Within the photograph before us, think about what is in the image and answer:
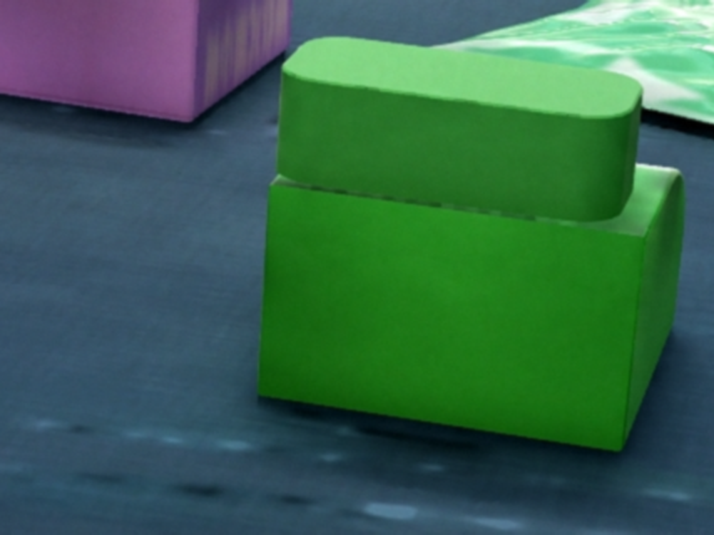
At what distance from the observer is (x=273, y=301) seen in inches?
19.62

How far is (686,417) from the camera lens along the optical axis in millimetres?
510

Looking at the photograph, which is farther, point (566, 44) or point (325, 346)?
point (566, 44)

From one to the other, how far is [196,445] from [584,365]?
6.5cm

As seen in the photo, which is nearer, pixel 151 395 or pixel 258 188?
pixel 151 395

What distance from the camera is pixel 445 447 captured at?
0.49 meters

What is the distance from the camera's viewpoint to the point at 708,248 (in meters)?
0.59

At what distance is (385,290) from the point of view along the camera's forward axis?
493mm

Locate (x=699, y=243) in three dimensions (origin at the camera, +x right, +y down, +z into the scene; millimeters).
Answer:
(69, -5, 596)

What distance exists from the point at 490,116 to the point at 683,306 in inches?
3.73

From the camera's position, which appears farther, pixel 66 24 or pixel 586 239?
pixel 66 24

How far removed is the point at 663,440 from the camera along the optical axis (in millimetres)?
500

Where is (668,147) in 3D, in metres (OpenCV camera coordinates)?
(0.069, -0.026, 0.655)

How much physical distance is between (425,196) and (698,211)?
139mm

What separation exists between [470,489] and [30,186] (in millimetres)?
160

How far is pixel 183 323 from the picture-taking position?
1.755 feet

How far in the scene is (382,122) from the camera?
486mm
